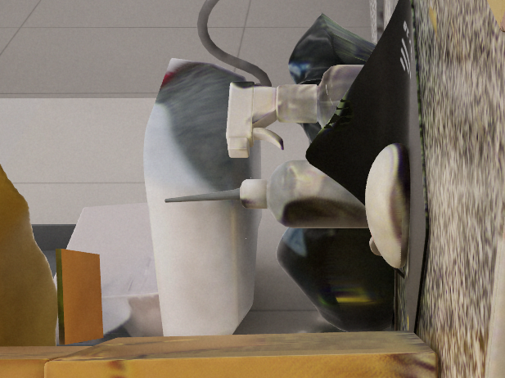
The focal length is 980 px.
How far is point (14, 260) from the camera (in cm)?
75.5
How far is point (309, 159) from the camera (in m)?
0.779
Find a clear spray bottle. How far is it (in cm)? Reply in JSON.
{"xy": [336, 83], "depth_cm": 76.4}
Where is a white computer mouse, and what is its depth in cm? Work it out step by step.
Pixel: (388, 183)
Edges: (387, 145), (387, 262)
Size in pixels = 262 - 145 = 117 px
True size ≈ 8.6 cm
Distance from the camera = focal length * true size / size in pixels = 980 * 8.6 / 117 = 72.0 cm
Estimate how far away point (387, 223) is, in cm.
69.8
